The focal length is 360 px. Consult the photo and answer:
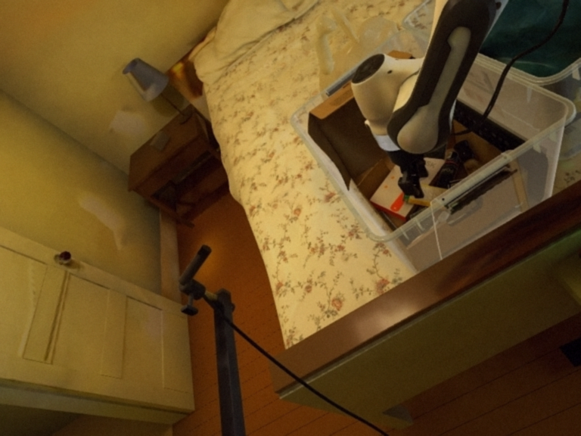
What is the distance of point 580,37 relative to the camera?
2.355ft

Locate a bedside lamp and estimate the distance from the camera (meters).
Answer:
(154, 79), 2.216 meters

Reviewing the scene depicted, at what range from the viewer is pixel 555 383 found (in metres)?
1.192

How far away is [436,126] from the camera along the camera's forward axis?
545mm

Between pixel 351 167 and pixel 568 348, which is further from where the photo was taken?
pixel 568 348

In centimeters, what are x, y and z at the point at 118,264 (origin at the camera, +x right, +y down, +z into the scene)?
(-106.2, 28.7, 219.2)

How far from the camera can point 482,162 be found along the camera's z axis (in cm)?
88.6

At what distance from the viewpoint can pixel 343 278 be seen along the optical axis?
93.0 cm

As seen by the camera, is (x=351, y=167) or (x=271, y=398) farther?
(x=271, y=398)

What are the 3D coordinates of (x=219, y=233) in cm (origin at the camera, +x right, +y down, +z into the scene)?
(-52.9, 11.5, 263.0)

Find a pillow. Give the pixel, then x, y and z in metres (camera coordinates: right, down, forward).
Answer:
(241, 20), at (-0.266, -1.076, 1.939)

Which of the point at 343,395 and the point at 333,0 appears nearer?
the point at 343,395

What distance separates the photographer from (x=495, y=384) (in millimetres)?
1281

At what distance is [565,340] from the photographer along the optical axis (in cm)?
123.4

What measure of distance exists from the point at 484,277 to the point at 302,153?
76.4 cm

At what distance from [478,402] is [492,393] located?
6.0cm

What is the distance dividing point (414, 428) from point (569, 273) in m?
0.958

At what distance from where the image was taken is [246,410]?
1.777 metres

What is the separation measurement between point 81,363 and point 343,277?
133.6 cm
